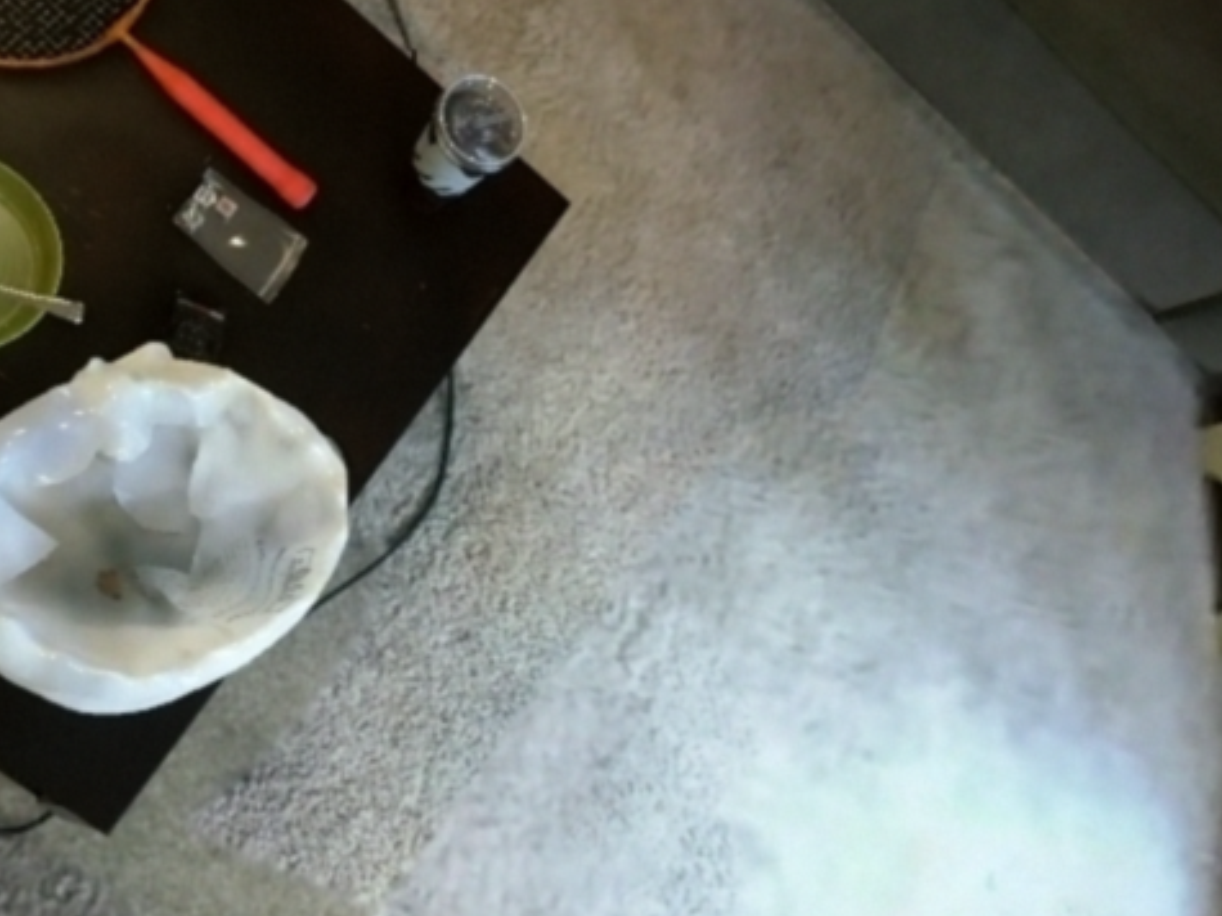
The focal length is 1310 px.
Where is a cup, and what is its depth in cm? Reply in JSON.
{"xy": [430, 183], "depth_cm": 125.5}
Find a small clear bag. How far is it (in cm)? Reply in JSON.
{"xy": [232, 243], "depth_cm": 122.8}
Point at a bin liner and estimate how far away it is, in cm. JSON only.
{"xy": [75, 551], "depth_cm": 107.4}
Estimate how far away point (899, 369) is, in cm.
204.9
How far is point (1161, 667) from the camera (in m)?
2.165
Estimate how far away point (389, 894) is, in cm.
160.8
